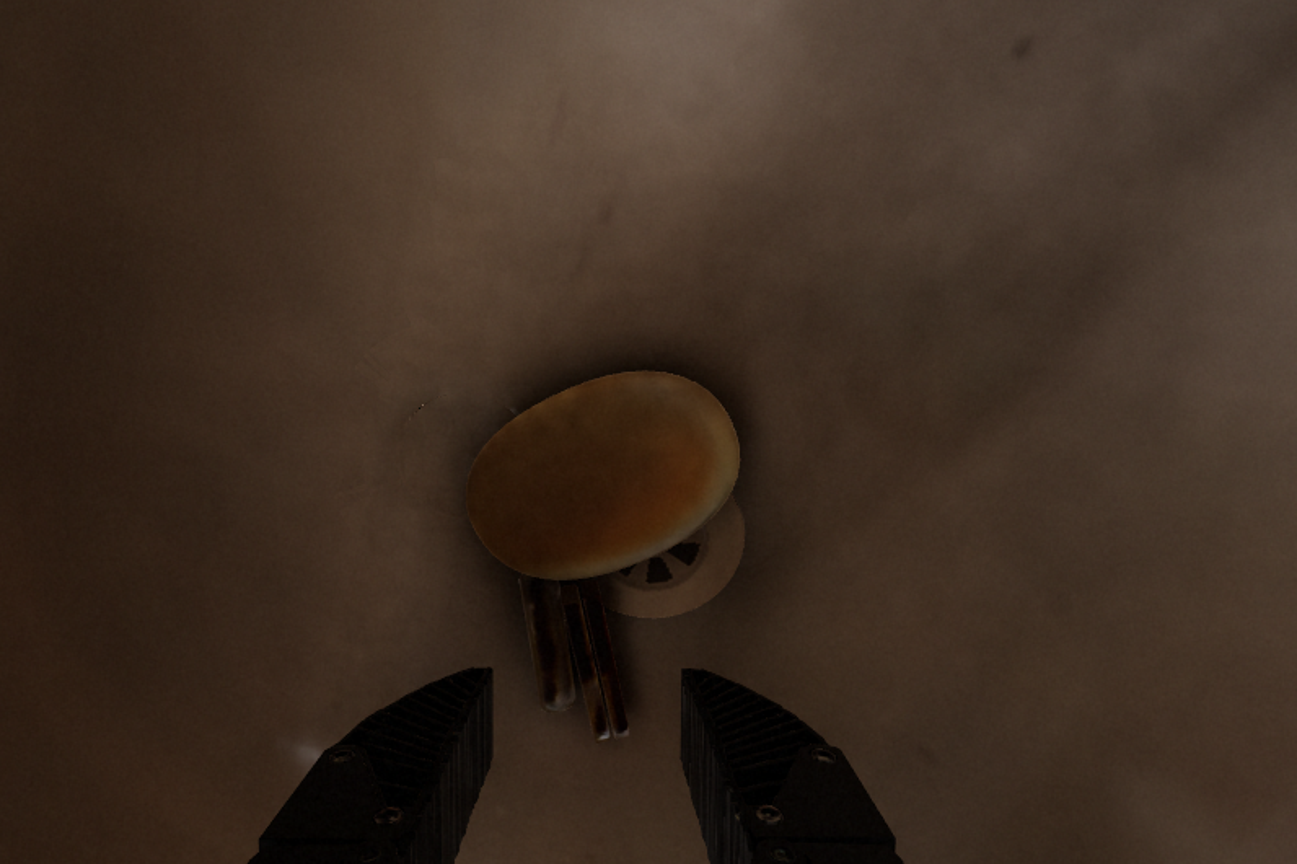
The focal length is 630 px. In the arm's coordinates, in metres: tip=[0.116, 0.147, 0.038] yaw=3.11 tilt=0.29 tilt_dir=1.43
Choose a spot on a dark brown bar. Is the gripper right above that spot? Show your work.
Dark brown bar: at (541, 597)
Where the gripper would land: (590, 665)
Offset right in the image ≈ -0.015 m
Offset up in the image ≈ 0.023 m
Image right, in the arm's axes = (cos(yaw), sin(yaw)) = (cos(3.11), sin(3.11)) = (-1.000, 0.032)
Image up, in the arm's axes = (-sin(yaw), cos(yaw)) = (-0.032, -1.000)
Move = offset right × image right + offset up × image up = -0.015 × (-1.000, 0.032) + 0.023 × (-0.032, -1.000) = (0.014, -0.023) m
New position = tip + move = (0.116, 0.147) + (0.014, -0.023) = (0.130, 0.124) m
Length of the move = √(0.014² + (-0.023)²) = 0.027 m
Lined up (within 0.02 m)? 0.027 ≥ 0.02, so no
